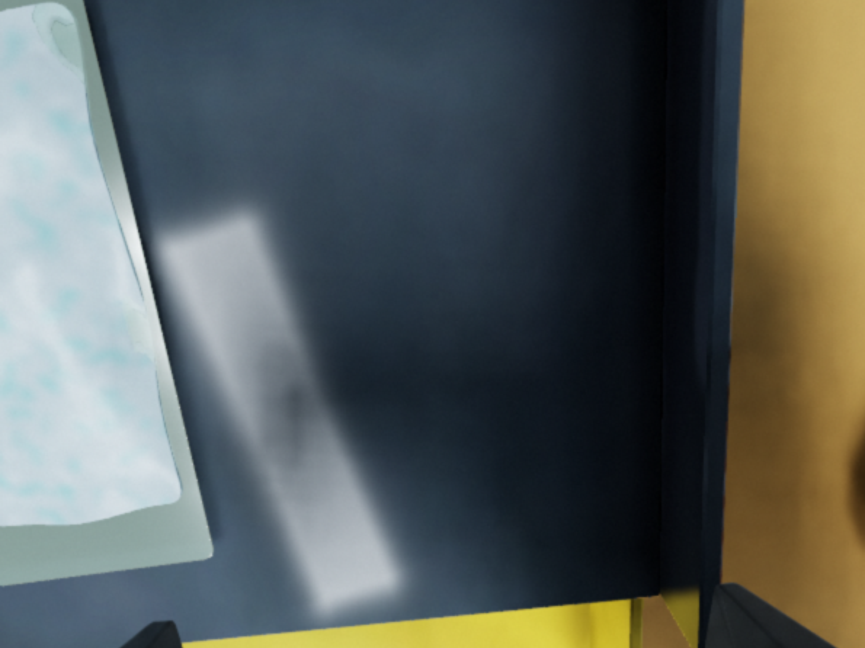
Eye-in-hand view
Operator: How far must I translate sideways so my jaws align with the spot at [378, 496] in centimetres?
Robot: left: 1.3
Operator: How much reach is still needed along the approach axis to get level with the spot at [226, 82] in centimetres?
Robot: 6.2
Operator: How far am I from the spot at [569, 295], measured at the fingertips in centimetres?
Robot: 6.7
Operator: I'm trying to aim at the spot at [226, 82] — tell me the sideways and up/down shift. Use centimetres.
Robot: left: 3.5, up: 6.6
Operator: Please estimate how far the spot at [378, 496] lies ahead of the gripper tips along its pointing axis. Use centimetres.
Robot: 4.6
